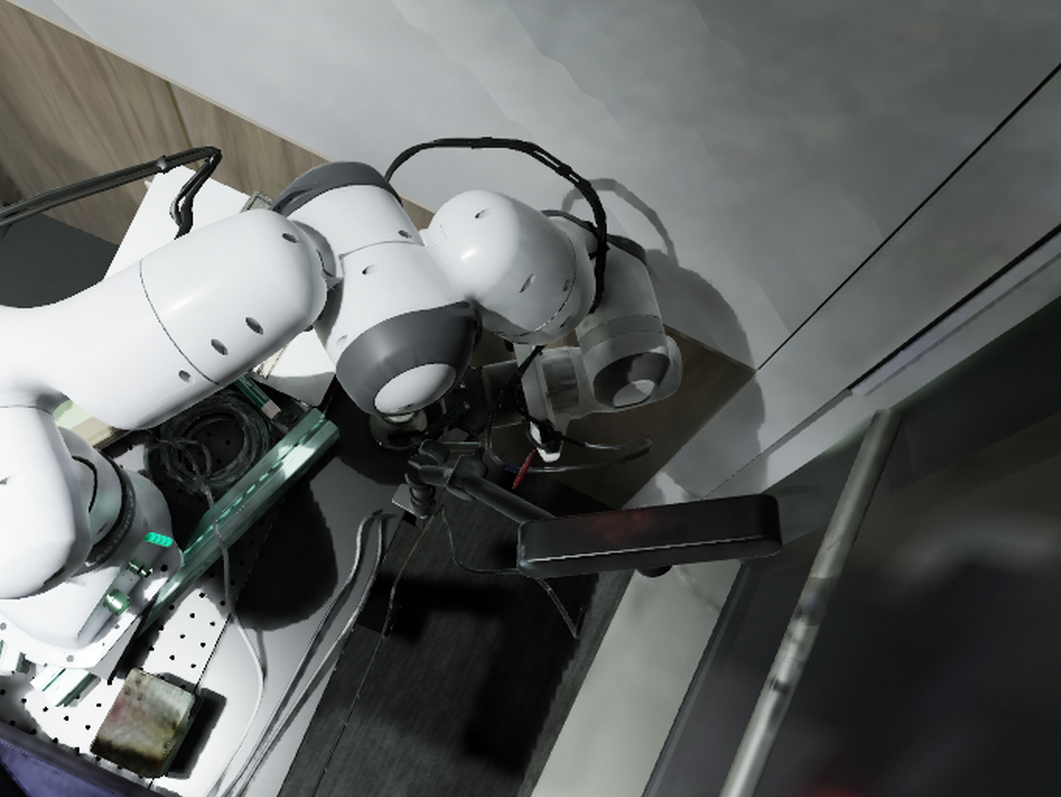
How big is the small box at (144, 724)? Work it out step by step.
True span ≈ 9.7 cm
Opposite edges: (123, 768), (167, 680)
Span in the image = √((167 - 123)² + (768 - 680)²) = 98 px
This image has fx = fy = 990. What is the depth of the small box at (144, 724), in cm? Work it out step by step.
Depth = focal length · true span / span in the image = 990 · 9.7 / 98 = 98.0 cm
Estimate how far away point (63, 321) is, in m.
0.708
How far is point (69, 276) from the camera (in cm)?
122.6
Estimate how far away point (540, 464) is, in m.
2.200
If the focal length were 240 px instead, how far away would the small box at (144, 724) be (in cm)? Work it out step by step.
Depth = focal length · true span / span in the image = 240 · 9.7 / 98 = 23.8 cm
